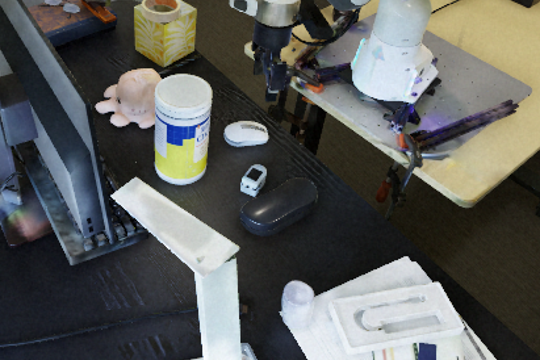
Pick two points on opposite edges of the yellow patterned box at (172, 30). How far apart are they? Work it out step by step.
Physical size ≈ 15.2 cm
Opposite edges: (135, 30), (195, 30)
Apparent size = 195 - 135 = 60 px
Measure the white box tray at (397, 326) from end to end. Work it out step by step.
Physical size ≈ 21.8 cm
Opposite edges: (328, 329), (453, 306)
Apparent size = sqrt((453 - 328)^2 + (329 - 306)^2) = 127 px
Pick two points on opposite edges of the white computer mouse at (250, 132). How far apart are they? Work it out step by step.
Physical size ≈ 9.4 cm
Opposite edges: (224, 135), (266, 131)
Apparent size = sqrt((266 - 224)^2 + (135 - 131)^2) = 42 px
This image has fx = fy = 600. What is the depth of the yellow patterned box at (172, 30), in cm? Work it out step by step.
Depth = focal length * physical size / apparent size = 600 * 15.2 / 60 = 152.0 cm
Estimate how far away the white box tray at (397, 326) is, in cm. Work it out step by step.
Depth = focal length * physical size / apparent size = 600 * 21.8 / 127 = 103.0 cm
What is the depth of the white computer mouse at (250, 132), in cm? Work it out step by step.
Depth = focal length * physical size / apparent size = 600 * 9.4 / 42 = 134.3 cm
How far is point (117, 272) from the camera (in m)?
1.067
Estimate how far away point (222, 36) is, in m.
2.965
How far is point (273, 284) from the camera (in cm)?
106.4
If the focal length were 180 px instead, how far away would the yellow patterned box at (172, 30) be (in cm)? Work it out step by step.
Depth = focal length * physical size / apparent size = 180 * 15.2 / 60 = 45.6 cm
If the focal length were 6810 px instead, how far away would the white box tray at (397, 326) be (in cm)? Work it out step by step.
Depth = focal length * physical size / apparent size = 6810 * 21.8 / 127 = 1169.0 cm
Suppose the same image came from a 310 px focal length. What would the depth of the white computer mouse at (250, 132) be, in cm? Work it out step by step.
Depth = focal length * physical size / apparent size = 310 * 9.4 / 42 = 69.4 cm
